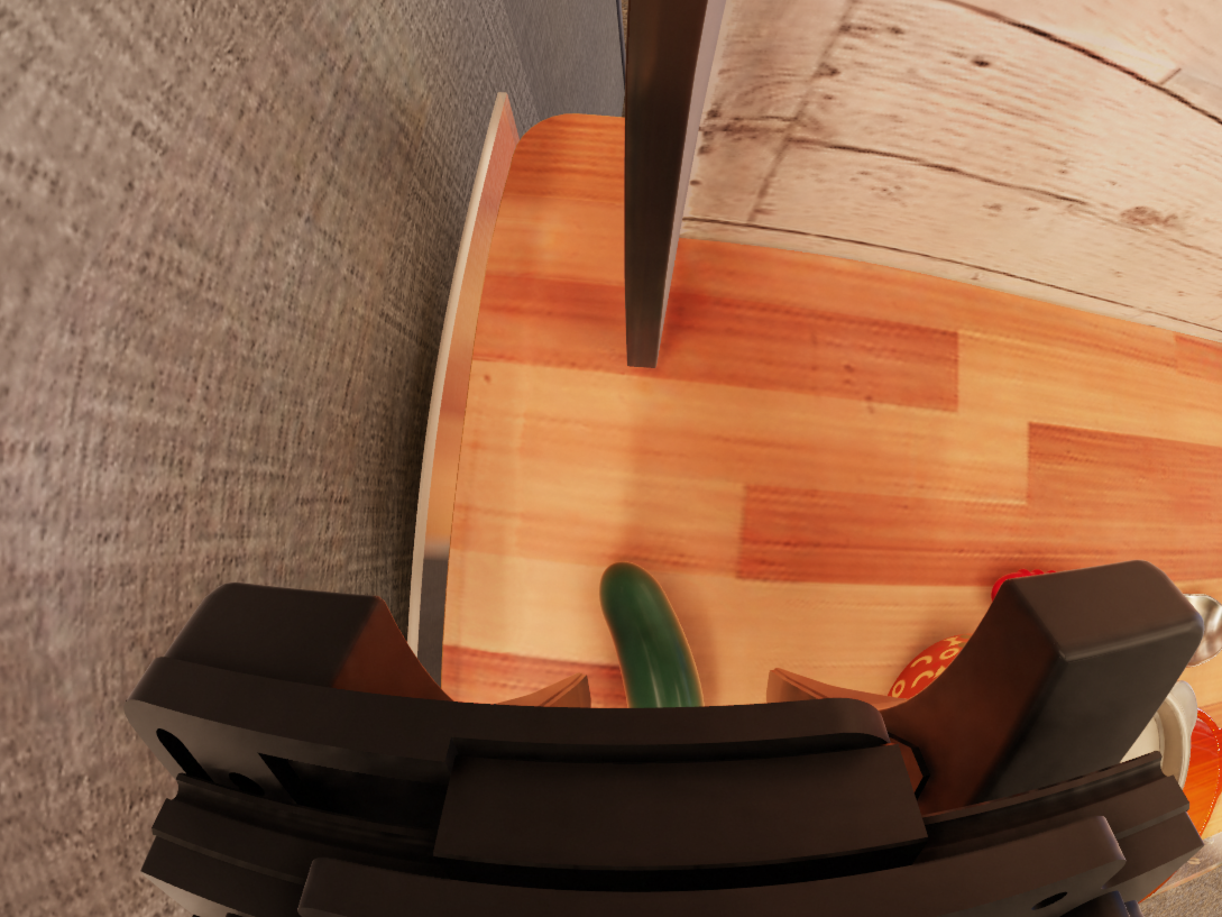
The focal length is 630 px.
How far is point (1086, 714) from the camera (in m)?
0.046
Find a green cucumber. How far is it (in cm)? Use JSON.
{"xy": [634, 599], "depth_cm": 16.8}
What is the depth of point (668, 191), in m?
0.097
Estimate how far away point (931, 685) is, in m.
0.064
